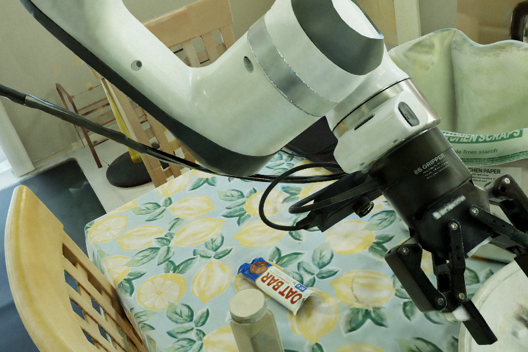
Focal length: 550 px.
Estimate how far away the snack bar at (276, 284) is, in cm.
77.4
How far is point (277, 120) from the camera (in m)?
0.430
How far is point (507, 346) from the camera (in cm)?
59.2
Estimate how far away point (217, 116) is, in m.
0.438
